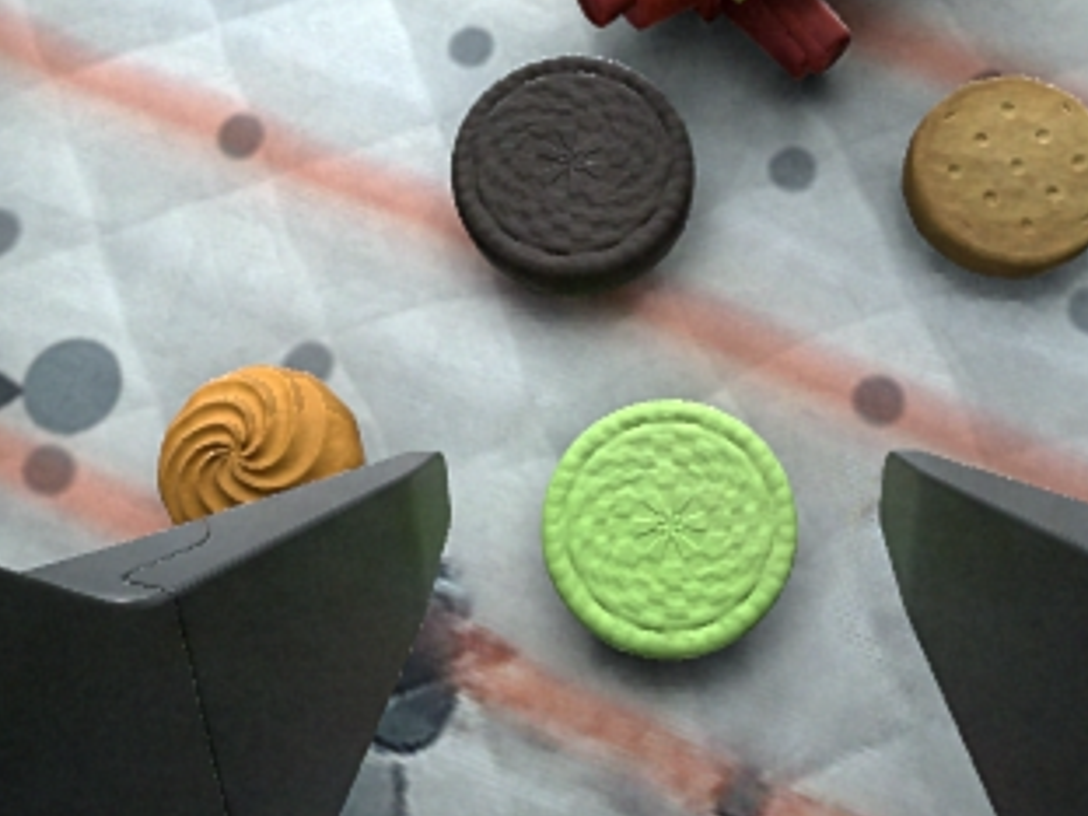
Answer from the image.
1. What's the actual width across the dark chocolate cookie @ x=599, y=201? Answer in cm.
4.2 cm
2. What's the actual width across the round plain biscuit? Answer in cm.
3.8 cm
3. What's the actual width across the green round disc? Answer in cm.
4.0 cm
